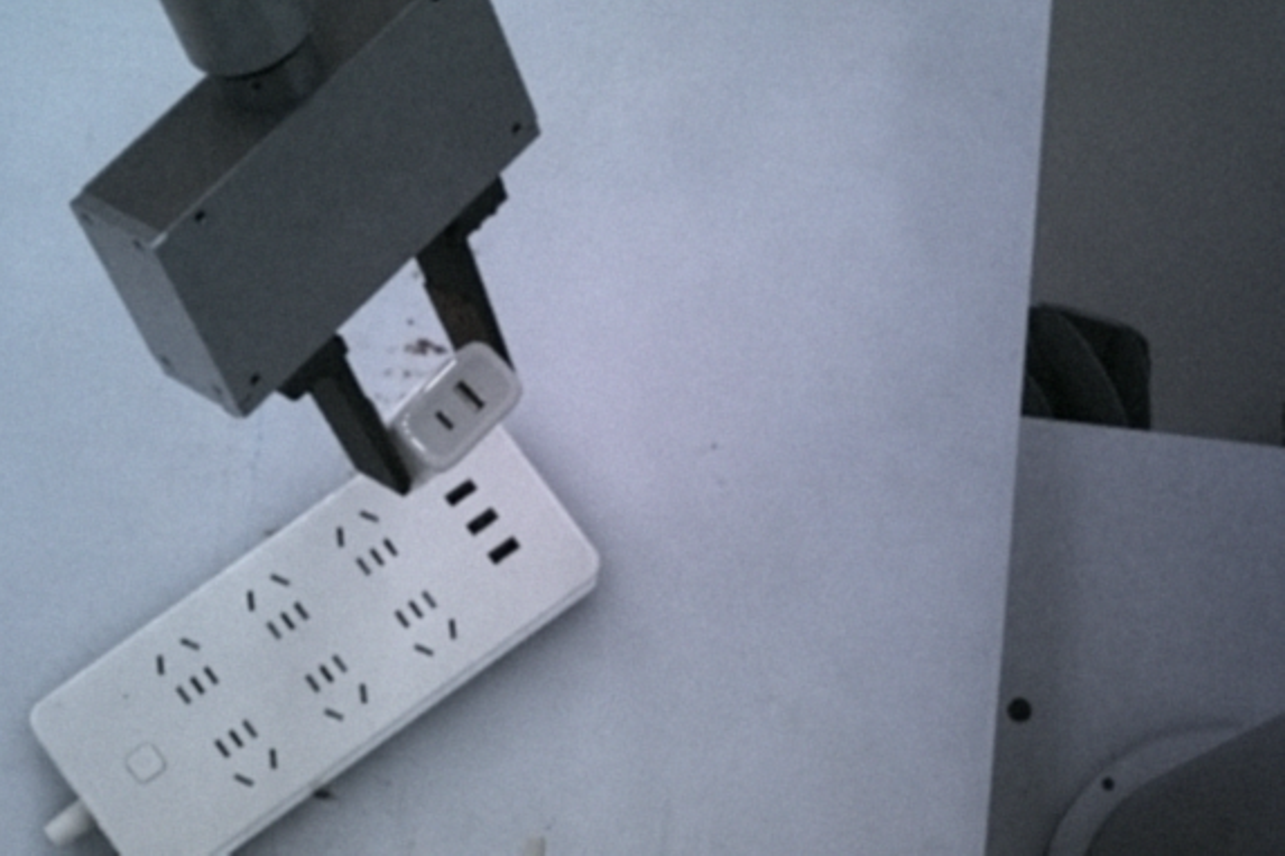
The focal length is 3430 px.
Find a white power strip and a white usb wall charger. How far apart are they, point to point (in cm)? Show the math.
White power strip: pixel (218, 695), depth ≈ 130.1 cm
White usb wall charger: pixel (469, 382), depth ≈ 119.6 cm
Offset across the image ≈ 15.4 cm
Depth offset = 130.1 - 119.6 = 10.5 cm
Total distance = sqrt(offset across the image^2 + depth offset^2) = sqrt(15.4^2 + 10.5^2) = 18.6 cm
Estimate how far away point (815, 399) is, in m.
1.371
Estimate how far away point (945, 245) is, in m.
1.388
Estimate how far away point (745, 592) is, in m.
1.352
